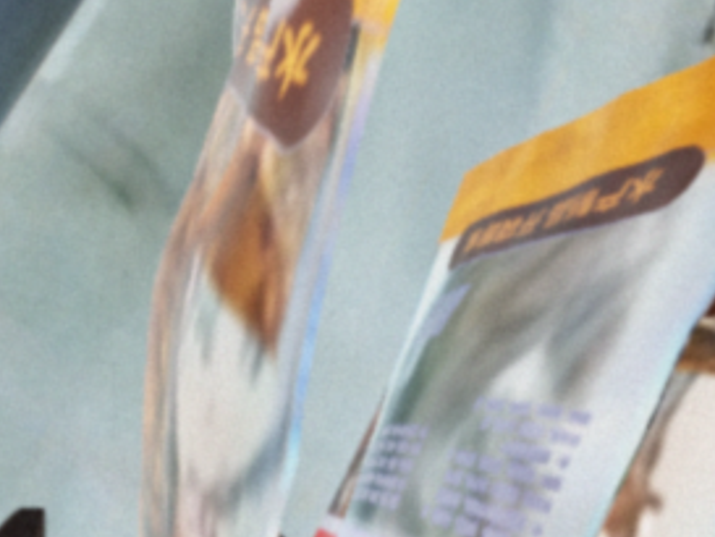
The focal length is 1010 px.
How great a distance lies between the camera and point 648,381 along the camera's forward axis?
0.515 ft

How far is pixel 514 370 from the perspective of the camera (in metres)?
0.19

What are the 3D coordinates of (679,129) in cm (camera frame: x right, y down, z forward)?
(5.8, -2.5, 19.1)

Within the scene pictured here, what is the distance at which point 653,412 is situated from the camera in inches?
5.95

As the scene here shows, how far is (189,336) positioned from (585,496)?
83 millimetres

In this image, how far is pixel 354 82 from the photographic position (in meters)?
0.06

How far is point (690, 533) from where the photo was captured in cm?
19.2

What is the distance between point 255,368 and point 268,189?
0.050 ft

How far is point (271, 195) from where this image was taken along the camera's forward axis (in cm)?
8.2

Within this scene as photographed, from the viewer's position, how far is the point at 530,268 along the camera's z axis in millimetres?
210

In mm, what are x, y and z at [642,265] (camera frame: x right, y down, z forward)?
(47, -1, 174)

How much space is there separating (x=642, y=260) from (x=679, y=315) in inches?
0.70

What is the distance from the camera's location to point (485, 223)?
25.8 centimetres

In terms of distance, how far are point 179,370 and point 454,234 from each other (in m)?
0.20
